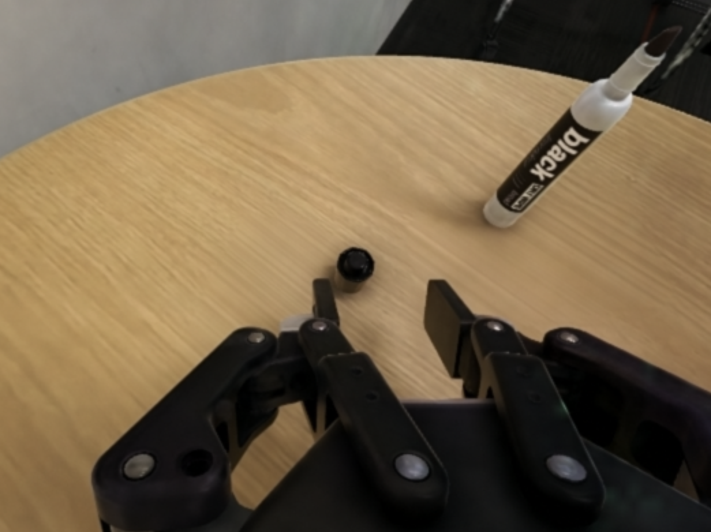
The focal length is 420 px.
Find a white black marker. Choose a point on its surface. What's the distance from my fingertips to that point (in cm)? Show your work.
Where the fingertips would meet: pixel (379, 299), depth ≈ 17.1 cm
White black marker: pixel (572, 146), depth ≈ 17.1 cm
Forward = object depth − fingertip depth = 17.1 − 17.1 = 0.0 cm
Right of the fingertips ≈ 7.9 cm
Down from the fingertips ≈ -6.2 cm
Total distance = √(forward² + right² + down²) = √(0.0² + 7.9² + (-6.2)²) = 10.0 cm
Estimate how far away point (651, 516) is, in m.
0.068
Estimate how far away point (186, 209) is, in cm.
23.8
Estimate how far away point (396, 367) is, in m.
0.206
